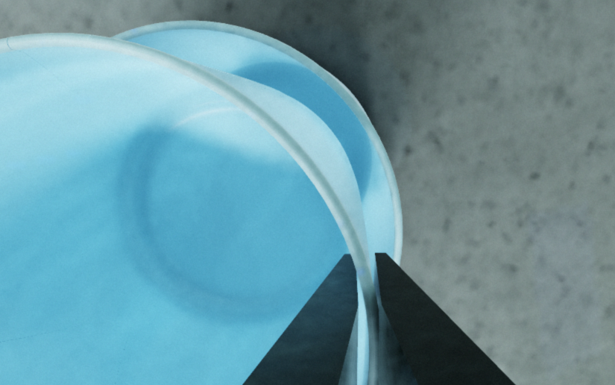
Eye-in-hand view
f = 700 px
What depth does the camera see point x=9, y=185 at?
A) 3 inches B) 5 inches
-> B)
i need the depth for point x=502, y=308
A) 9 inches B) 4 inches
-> A)
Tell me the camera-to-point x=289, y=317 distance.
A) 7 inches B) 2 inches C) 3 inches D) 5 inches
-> A)
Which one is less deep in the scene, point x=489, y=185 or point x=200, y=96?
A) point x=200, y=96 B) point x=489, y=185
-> A)
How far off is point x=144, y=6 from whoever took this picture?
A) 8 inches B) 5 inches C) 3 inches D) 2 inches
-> A)
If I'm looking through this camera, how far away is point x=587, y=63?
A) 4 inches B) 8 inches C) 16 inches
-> B)
